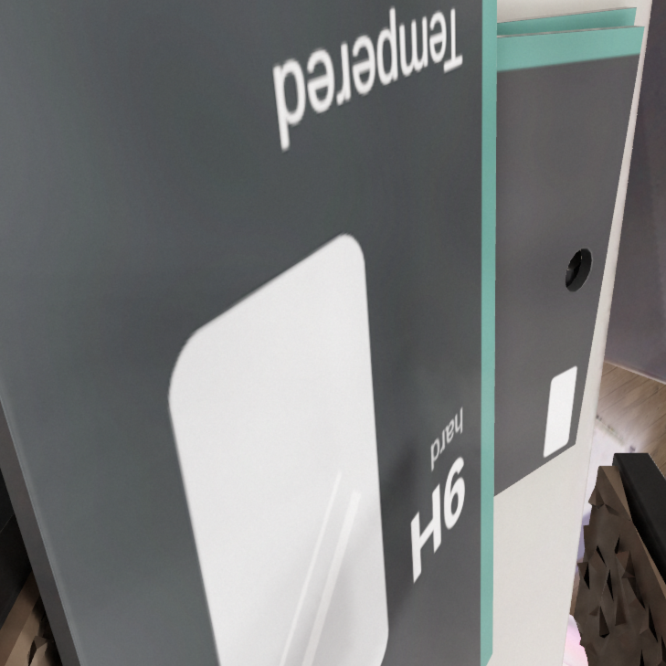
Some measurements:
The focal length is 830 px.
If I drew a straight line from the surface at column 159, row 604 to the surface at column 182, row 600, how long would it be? 0.004 m
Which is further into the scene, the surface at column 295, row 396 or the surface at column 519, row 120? the surface at column 519, row 120
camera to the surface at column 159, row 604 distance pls 0.082 m
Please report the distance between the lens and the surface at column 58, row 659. 0.082 m
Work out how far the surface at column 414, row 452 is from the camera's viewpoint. 0.132 m
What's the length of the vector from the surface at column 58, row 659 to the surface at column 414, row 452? 0.066 m
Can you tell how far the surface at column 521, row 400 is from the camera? 0.184 m
